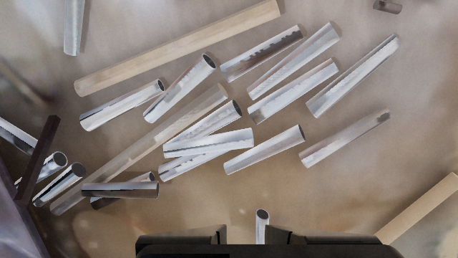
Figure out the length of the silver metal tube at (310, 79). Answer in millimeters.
~40 millimetres
